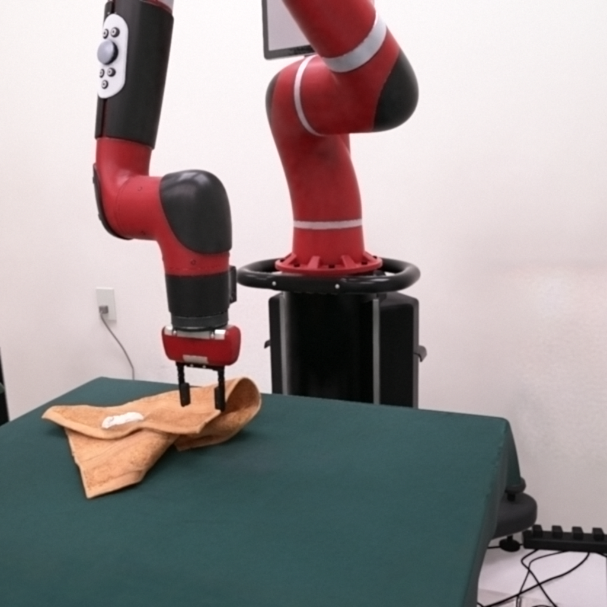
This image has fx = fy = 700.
extra depth of the surface at (134,321) over the surface at (63,593)	5.8 feet.
farther item, the surface at (31,294) vs the surface at (434,201)	The surface at (31,294).
the surface at (117,256) depth estimate	7.9 feet.
the surface at (28,222) distance from viewpoint	8.3 feet.
distance from camera to the surface at (39,296)	8.5 feet.
estimated 3D distance, the surface at (434,201) to the surface at (39,296)	4.9 feet.
